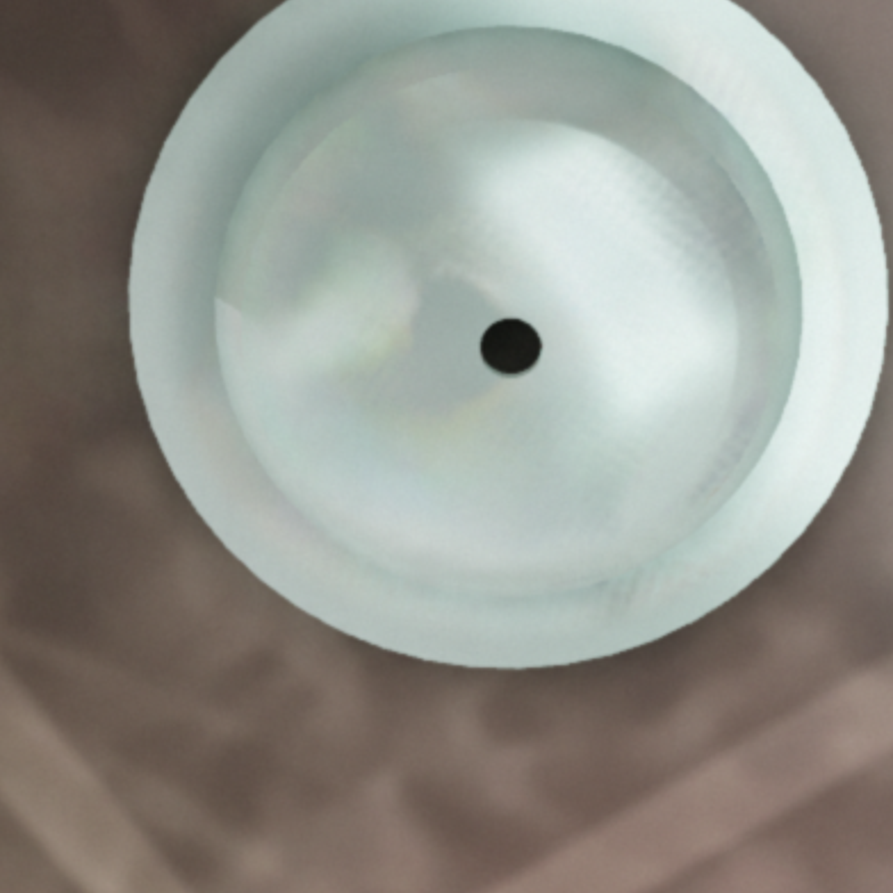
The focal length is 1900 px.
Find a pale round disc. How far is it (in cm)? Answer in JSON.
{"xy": [281, 356], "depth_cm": 12.2}
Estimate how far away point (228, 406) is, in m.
0.128
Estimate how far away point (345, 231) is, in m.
0.119
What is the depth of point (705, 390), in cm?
12.3
